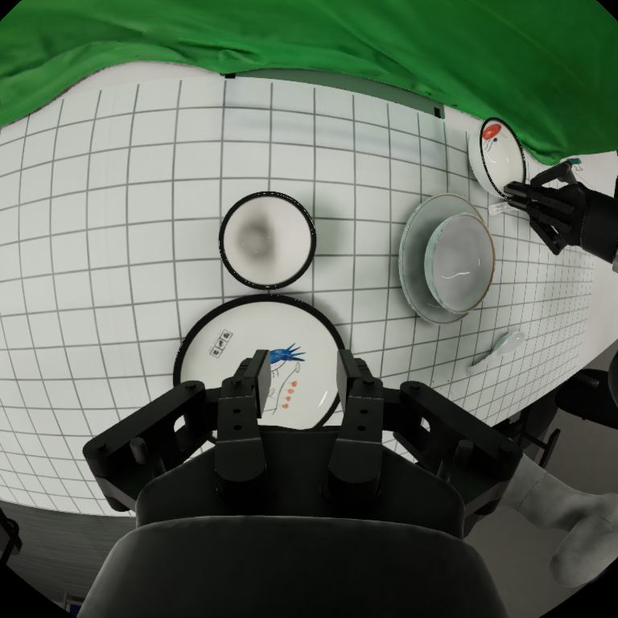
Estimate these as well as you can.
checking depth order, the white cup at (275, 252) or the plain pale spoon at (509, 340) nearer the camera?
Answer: the white cup
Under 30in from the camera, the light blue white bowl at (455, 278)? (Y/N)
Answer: Y
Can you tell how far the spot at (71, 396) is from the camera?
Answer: 24.4cm
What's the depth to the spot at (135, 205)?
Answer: 23.2cm
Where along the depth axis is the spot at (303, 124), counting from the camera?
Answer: 26.4cm
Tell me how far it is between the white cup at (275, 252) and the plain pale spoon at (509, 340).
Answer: 44.9cm
